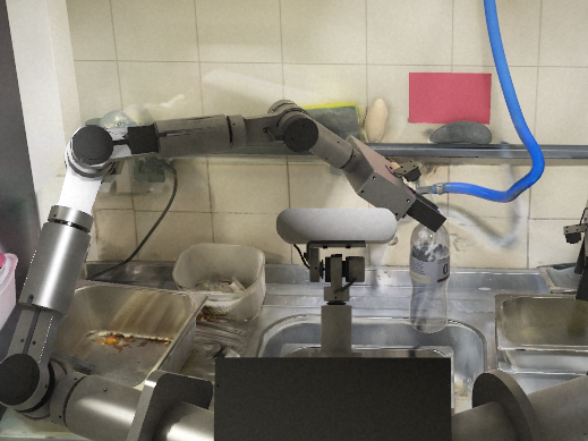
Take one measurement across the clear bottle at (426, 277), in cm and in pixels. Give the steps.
Physical size ≈ 6.1 cm
Edges: (410, 277), (448, 279)
Apparent size = √((448 - 410)² + (279 - 277)²) = 38 px
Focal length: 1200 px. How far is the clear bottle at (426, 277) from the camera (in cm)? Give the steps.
Distance = focal length × physical size / apparent size = 1200 × 6.1 / 38 = 192.6 cm
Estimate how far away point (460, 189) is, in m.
2.118
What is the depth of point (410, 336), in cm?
230.5
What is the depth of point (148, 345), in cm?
221.9
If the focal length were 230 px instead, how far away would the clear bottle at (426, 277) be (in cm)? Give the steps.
Distance = focal length × physical size / apparent size = 230 × 6.1 / 38 = 36.9 cm
